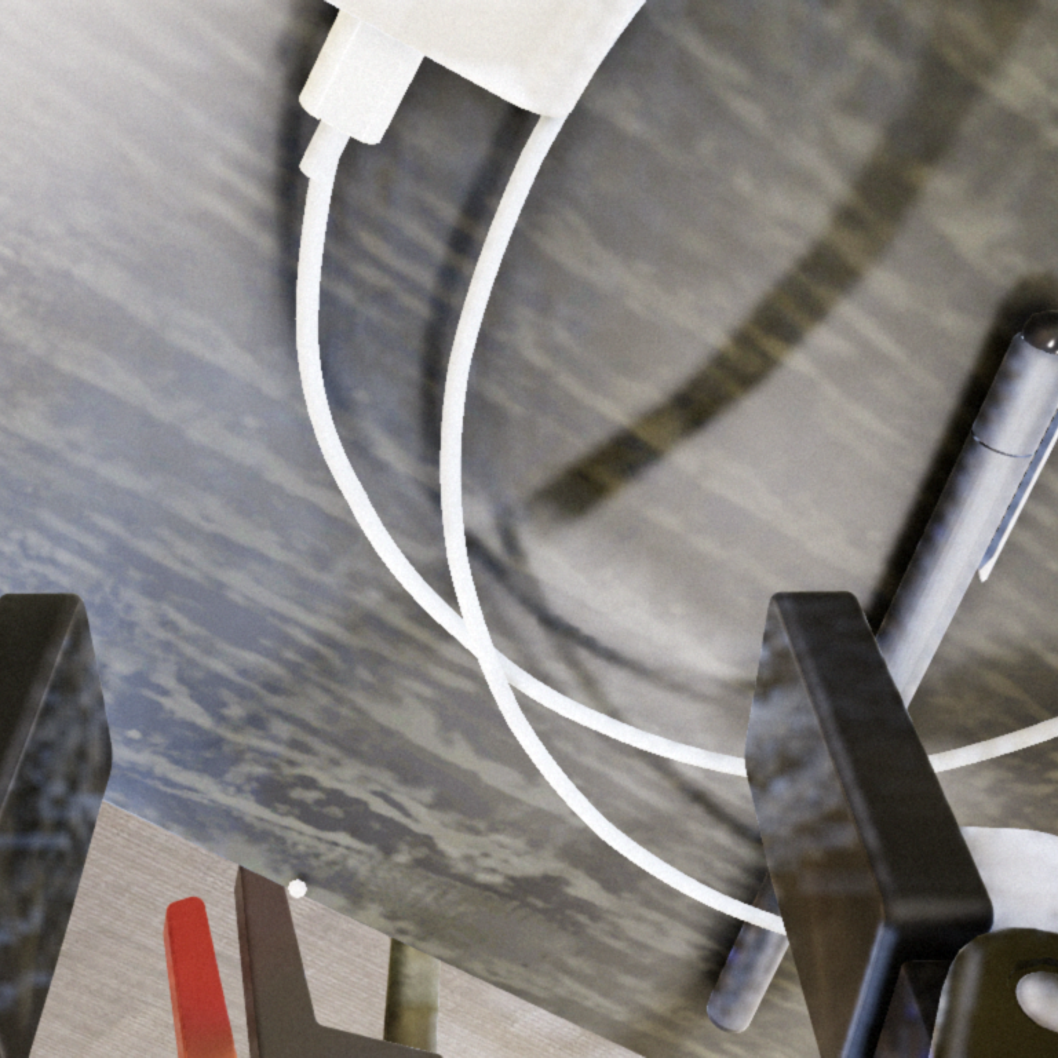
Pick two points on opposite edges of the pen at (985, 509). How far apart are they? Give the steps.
True size ≈ 1.1 cm
Edge pixels: (943, 490), (1015, 523)
Size in the image = √((1015 - 943)² + (523 - 490)²) = 79 px
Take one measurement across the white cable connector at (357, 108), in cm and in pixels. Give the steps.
True size ≈ 1.0 cm
Edge pixels: (305, 83), (388, 124)
Size in the image = √((388 - 305)² + (124 - 83)²) = 93 px
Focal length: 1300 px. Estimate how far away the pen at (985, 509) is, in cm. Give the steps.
Depth = focal length · true size / size in the image = 1300 · 1.1 / 79 = 18.1 cm
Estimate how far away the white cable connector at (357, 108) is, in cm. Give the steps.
Depth = focal length · true size / size in the image = 1300 · 1.0 / 93 = 14.0 cm
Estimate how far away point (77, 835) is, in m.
0.113
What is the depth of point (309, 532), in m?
0.198
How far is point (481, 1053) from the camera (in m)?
1.530
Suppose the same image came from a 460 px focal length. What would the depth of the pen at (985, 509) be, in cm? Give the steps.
Depth = focal length · true size / size in the image = 460 · 1.1 / 79 = 6.4 cm
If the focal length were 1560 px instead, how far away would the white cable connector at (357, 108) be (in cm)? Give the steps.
Depth = focal length · true size / size in the image = 1560 · 1.0 / 93 = 16.8 cm
